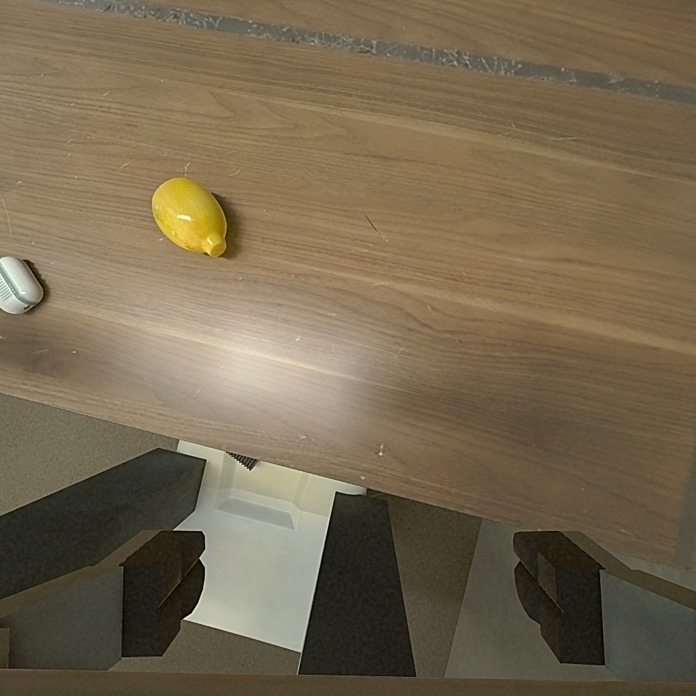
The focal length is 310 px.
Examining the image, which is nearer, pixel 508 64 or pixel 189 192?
pixel 189 192

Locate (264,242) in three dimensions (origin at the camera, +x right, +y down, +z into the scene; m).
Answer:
(-0.092, -0.116, 0.349)

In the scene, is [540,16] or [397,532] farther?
[397,532]

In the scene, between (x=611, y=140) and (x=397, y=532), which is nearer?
(x=611, y=140)

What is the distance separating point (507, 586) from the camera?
36.66 inches

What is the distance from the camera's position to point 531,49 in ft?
1.124

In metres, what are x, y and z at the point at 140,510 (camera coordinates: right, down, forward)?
(-0.400, 0.313, 0.606)

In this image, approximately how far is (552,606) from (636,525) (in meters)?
0.381

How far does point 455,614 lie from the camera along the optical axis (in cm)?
117.0

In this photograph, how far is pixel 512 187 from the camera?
33.8 cm

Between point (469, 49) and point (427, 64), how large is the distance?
0.157ft

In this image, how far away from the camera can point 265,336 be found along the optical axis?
0.345 m

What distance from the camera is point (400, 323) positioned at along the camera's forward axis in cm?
33.9

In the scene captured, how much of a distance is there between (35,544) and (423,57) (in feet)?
2.643

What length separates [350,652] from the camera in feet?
1.282

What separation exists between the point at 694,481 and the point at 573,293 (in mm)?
223

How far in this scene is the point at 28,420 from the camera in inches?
50.02

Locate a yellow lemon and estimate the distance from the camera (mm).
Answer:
[195, 221], 299 mm
